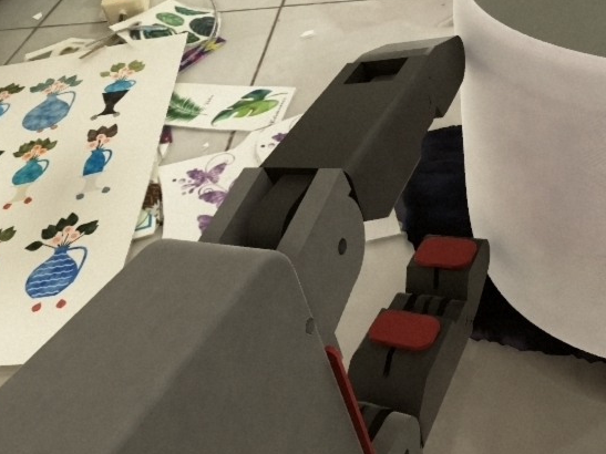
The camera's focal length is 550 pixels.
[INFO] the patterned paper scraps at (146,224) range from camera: 537 millimetres
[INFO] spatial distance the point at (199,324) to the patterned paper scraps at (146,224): 429 millimetres
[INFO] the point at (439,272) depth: 332 millimetres
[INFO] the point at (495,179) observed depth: 314 millimetres
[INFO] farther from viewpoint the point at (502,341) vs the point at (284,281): the point at (502,341)
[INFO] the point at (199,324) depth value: 129 millimetres
